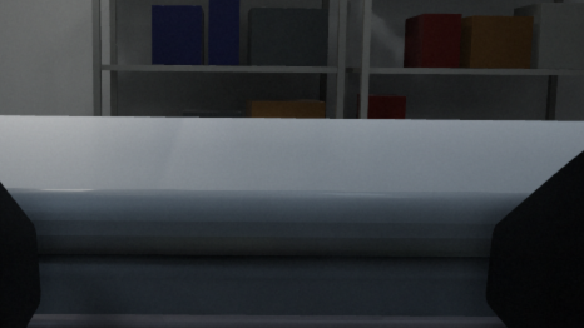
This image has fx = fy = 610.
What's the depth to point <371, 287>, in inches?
about 3.9 inches
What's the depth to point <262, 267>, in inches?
about 3.8 inches
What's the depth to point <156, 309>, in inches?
about 3.7 inches
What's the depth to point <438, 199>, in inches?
about 3.8 inches
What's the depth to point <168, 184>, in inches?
about 3.8 inches
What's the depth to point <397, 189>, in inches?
about 3.9 inches
